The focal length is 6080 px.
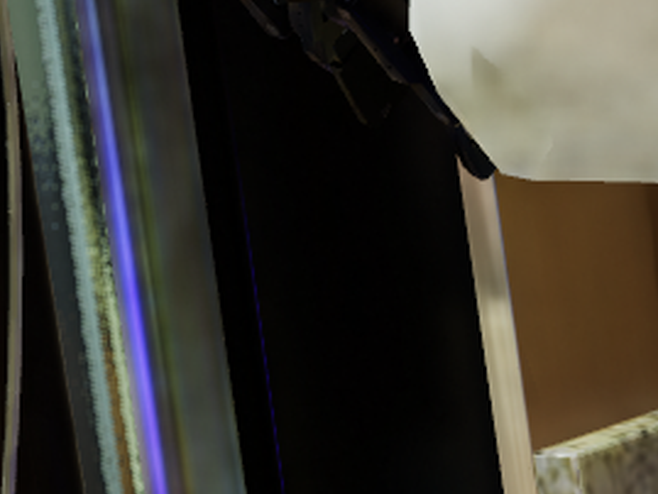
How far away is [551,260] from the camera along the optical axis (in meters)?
2.35

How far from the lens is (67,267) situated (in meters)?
2.24

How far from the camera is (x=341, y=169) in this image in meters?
2.30

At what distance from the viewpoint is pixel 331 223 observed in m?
2.29

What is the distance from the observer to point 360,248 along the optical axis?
7.567ft

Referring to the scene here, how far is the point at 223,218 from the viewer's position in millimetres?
2264

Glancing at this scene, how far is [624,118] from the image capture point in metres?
1.62
